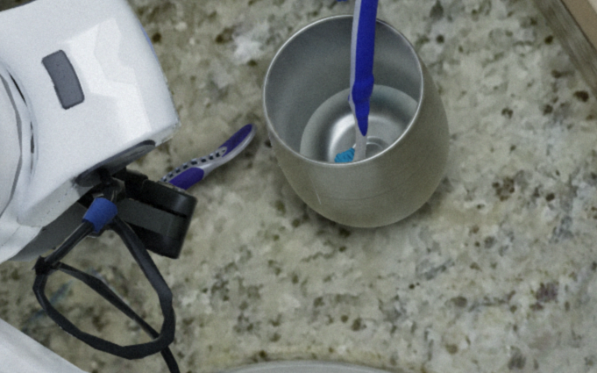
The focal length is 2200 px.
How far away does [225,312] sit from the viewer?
3.737 ft

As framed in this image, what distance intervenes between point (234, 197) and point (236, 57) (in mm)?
80

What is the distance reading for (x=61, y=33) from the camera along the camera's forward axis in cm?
78.6

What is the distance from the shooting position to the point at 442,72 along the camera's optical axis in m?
1.162

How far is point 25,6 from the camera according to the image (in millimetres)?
788

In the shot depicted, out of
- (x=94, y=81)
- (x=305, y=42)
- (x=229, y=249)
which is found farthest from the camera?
(x=229, y=249)

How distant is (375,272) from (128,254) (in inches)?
5.22

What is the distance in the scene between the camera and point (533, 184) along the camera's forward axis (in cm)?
113.3

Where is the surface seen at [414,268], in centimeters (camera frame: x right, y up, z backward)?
(5.9, -4.2, -112.9)

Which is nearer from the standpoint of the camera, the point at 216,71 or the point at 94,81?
the point at 94,81

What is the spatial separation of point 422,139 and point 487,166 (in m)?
0.094

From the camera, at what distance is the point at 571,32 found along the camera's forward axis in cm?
110.8

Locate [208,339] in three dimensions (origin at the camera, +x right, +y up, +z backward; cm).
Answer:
(-4.7, -7.9, -113.6)

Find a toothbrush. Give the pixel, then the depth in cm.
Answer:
(367,18), 104.5 cm

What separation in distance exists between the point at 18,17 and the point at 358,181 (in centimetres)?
29.9

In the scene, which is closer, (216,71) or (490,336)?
(490,336)

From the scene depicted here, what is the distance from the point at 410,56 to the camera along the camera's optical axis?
1073 mm

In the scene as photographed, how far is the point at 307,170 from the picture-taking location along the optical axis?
1051mm
